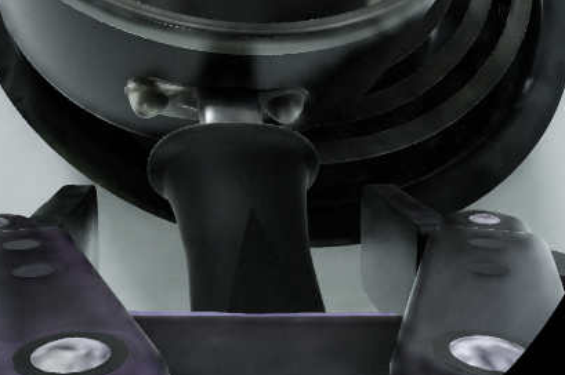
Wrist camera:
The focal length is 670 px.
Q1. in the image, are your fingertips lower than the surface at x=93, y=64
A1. yes

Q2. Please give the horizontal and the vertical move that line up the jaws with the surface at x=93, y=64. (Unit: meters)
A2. 0.033 left; 0.035 up

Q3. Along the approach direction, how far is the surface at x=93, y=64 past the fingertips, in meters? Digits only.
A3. 0.034

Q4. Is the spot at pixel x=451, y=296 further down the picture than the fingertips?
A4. yes

